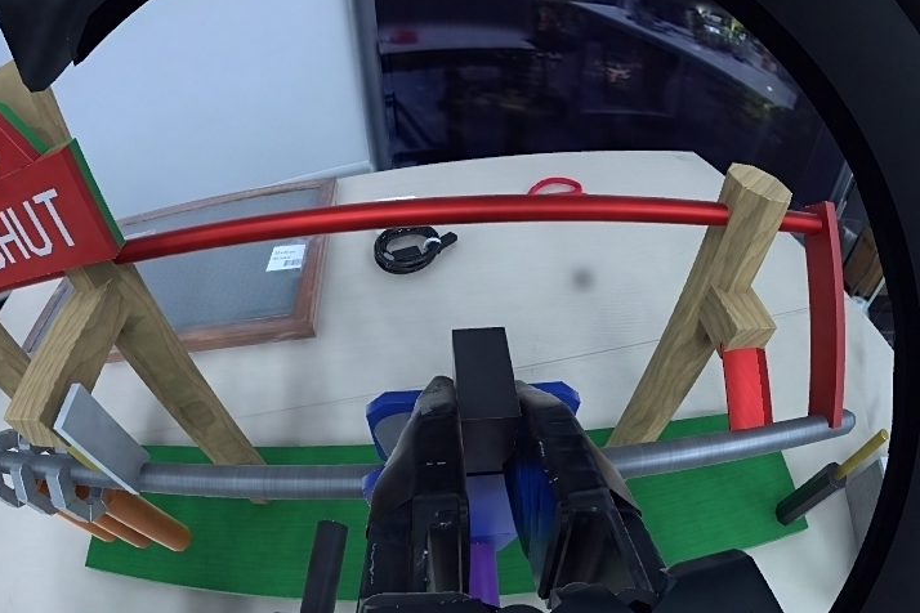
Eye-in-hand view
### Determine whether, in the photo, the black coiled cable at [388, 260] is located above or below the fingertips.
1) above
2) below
1) above

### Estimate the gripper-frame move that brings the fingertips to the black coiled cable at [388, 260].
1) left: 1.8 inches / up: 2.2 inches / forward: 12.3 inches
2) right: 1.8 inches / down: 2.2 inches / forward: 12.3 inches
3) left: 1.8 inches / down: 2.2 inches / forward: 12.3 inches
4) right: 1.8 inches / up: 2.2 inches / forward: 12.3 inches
3) left: 1.8 inches / down: 2.2 inches / forward: 12.3 inches

